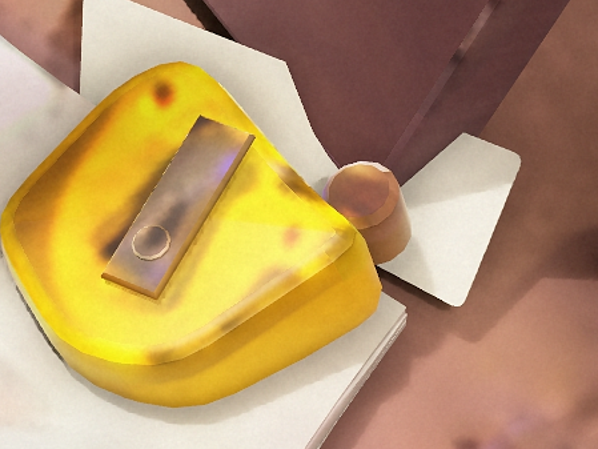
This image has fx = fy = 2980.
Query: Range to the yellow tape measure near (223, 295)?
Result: 0.513 m
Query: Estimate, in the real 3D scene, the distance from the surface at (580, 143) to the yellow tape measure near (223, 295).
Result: 0.088 m
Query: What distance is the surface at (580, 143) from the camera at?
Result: 0.564 m
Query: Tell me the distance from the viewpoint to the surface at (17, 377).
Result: 0.524 m
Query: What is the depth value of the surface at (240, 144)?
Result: 0.525 m
